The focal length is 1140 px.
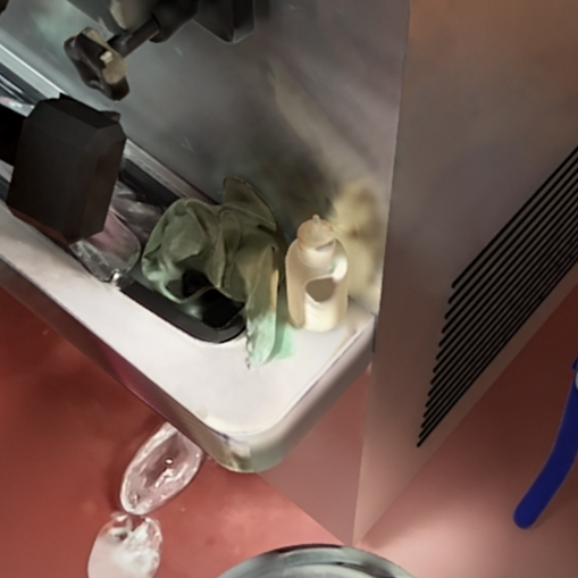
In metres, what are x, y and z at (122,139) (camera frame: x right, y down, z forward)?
(-0.078, -0.071, 0.544)

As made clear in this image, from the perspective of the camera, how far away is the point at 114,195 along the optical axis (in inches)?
37.66

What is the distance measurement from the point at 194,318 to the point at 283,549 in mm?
331

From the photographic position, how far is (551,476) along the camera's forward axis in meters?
1.432

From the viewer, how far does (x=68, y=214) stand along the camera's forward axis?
542 mm

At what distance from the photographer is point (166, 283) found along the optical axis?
2.953ft

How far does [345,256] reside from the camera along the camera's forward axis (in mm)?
832

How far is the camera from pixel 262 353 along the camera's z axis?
2.878 feet

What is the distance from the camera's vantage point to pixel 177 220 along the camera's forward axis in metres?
0.911

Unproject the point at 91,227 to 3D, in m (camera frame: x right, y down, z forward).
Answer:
(-0.095, -0.029, 0.557)

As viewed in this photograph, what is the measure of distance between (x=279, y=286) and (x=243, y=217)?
0.203ft

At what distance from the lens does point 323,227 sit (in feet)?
2.649

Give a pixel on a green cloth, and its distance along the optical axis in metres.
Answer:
(243, 243), 0.895 metres
